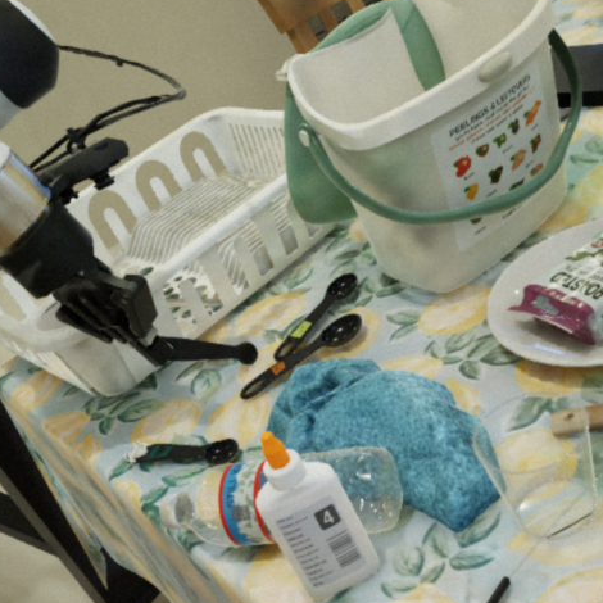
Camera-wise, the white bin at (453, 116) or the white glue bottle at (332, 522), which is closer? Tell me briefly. The white glue bottle, it seems.
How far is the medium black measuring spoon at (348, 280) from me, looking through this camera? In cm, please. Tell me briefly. Around 105.5 centimeters.
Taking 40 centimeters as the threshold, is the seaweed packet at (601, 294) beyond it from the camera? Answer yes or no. Yes
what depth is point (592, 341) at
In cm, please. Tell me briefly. The depth is 80.2 centimeters.
